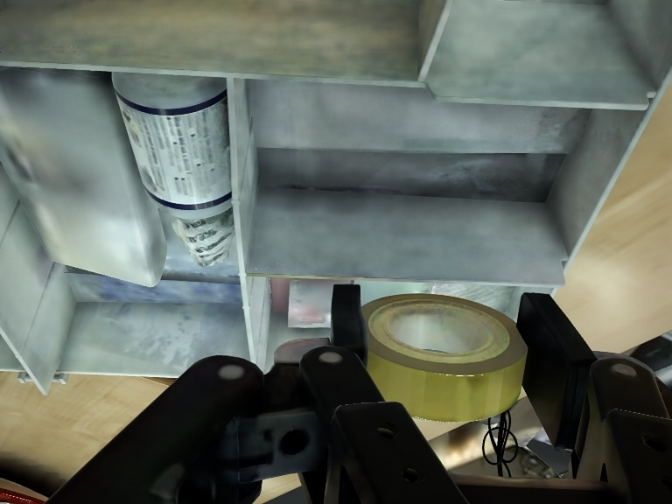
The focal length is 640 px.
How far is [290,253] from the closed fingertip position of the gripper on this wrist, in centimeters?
5.7

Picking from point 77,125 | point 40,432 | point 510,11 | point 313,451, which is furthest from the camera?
point 40,432

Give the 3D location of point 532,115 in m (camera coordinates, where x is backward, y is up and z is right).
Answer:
(-0.189, 0.040, 0.058)

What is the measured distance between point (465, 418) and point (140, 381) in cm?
26.8

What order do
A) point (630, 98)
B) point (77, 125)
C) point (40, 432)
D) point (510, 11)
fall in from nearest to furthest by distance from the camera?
point (630, 98) < point (510, 11) < point (77, 125) < point (40, 432)

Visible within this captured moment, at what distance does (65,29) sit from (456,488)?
14.5 centimetres

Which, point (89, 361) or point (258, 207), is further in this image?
point (89, 361)

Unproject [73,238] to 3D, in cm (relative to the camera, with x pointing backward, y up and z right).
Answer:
(-24.0, 0.5, -9.8)

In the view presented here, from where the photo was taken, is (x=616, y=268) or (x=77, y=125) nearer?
(x=77, y=125)

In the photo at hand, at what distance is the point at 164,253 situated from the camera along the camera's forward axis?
0.258 metres

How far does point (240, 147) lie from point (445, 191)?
7.9 cm

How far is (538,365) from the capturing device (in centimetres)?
15.2

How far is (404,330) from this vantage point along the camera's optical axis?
0.587ft

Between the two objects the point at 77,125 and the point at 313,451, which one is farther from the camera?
the point at 77,125

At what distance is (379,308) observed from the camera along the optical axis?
0.176 m

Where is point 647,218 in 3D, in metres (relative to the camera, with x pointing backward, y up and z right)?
(-0.254, 0.013, 0.123)

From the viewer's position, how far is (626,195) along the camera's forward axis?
9.62 inches

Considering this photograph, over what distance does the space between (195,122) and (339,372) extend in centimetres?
9.1

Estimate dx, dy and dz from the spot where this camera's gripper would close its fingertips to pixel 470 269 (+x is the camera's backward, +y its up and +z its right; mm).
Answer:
(-33, 13, 16)

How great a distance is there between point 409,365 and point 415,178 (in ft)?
0.279

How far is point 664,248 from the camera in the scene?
26.8cm

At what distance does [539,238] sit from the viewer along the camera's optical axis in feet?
0.699

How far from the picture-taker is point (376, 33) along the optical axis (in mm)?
168

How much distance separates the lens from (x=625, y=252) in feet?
0.888

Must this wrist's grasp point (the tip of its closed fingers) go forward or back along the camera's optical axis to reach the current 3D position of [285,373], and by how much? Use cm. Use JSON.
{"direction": "back", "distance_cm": 4.3}

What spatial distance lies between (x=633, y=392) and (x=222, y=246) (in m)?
0.152

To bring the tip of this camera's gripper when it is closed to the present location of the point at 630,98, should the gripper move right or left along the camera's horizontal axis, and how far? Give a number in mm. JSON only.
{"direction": "right", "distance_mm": 45}
